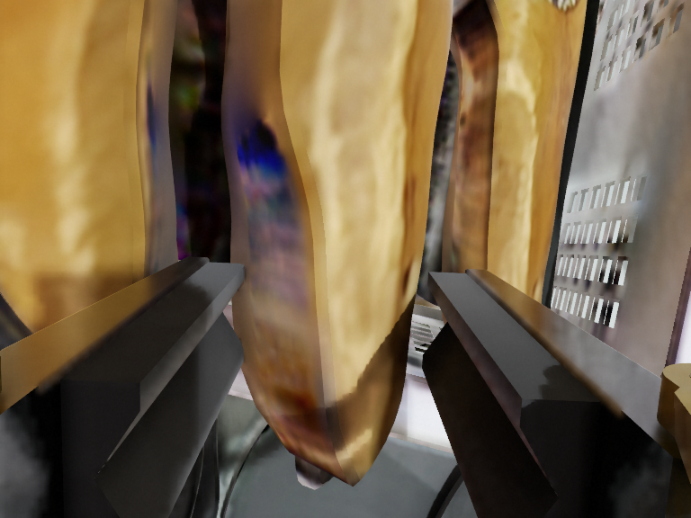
Is point <481, 127> still farther away than 2.1 cm along the line the tool tip is pointing?
Yes.
For a straight-on approach to point <481, 127>, what lateral and vertical repositioning does the gripper need first? I need it in centimetres.
3.9 cm to the right and 3.9 cm up should do it.
how far r the fingers from point <203, 252>
I need it in centimetres.
I estimate 12.1 cm.
Is the gripper going to be short of point <275, 446> even after moving 10 cm in the direction it points?
Yes.
